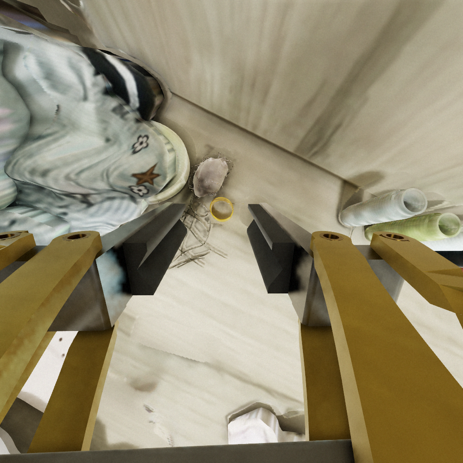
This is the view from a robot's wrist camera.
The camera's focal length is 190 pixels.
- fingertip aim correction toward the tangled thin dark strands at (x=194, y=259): Left: 1.8 cm, down: 3.4 cm
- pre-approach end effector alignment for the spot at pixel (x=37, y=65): Left: 10.4 cm, up: 9.0 cm
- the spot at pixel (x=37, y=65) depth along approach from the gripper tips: 1.8 cm
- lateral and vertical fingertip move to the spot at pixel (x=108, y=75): Left: 7.4 cm, up: 9.2 cm
